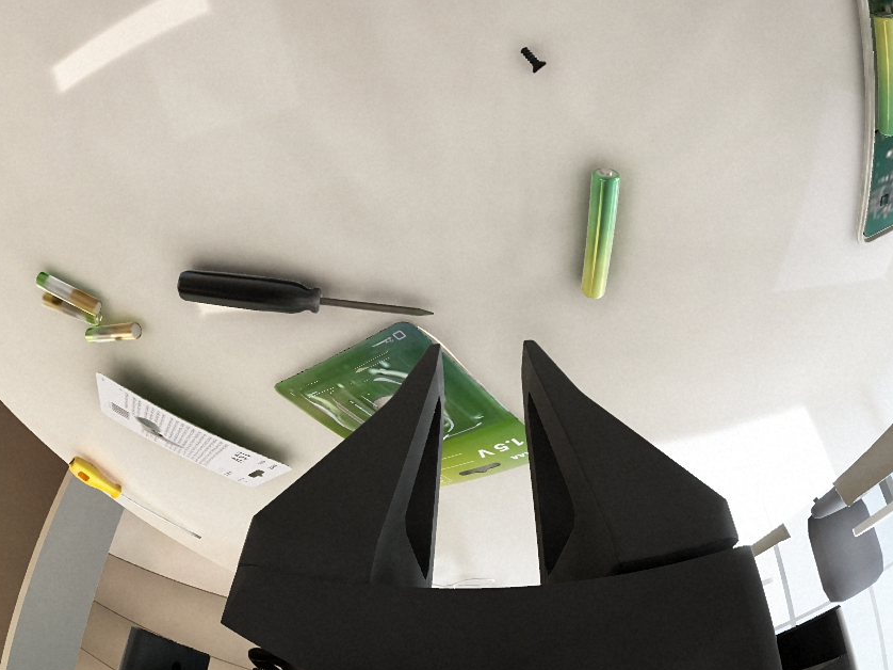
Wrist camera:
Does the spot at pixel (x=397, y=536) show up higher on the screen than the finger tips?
No.
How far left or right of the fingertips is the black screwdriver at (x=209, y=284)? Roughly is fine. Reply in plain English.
Just about 4 inches to the left.
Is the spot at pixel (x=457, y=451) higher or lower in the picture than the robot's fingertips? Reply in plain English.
In the picture, the spot at pixel (x=457, y=451) appears lower than the robot's fingertips.
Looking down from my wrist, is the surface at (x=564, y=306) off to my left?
No.
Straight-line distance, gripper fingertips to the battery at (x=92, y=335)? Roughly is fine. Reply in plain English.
Distance is 7 inches.
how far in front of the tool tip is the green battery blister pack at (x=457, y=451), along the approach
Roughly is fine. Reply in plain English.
About 1 inch along the axis.
